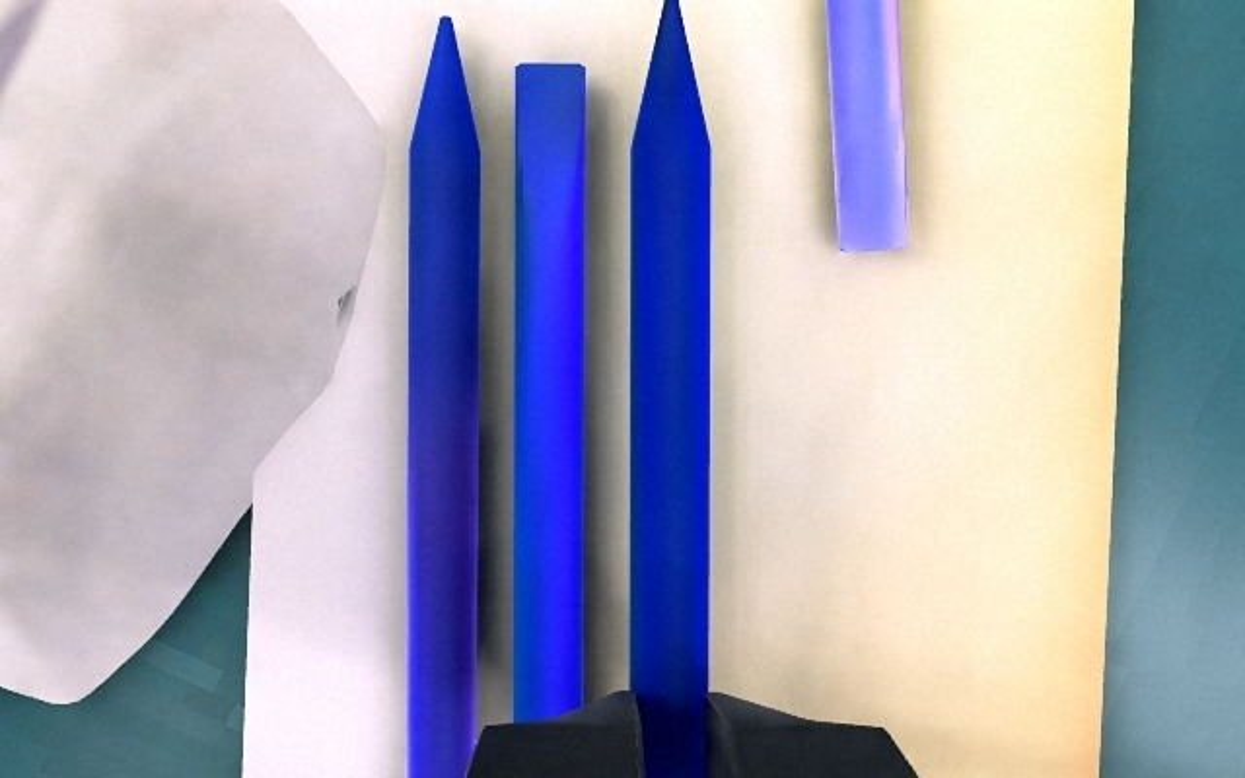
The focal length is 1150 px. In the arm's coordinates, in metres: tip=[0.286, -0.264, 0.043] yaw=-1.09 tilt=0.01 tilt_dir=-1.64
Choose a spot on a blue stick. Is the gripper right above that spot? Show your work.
Blue stick: pixel (860, 139)
Spot straight below the gripper: (661, 676)
Gap right in the picture ~ 0.022 m
Gap up in the picture ~ 0.064 m
Picture right, in the arm's axes = (cos(yaw), sin(yaw)) = (cos(-1.09), sin(-1.09)) = (0.462, -0.887)
Picture up, in the arm's axes = (-sin(yaw), cos(yaw)) = (0.887, 0.462)
Move = gap right * picture right + gap up * picture up = 0.022 * (0.462, -0.887) + 0.064 * (0.887, 0.462) = (0.067, 0.010) m
Goal = tip + move = (0.286, -0.264) + (0.067, 0.010) = (0.353, -0.254) m
Distance to move = sqrt(0.067**2 + 0.010**2) = 0.068 m
Lined up (within 0.02 m)? 0.068 >= 0.02, so no
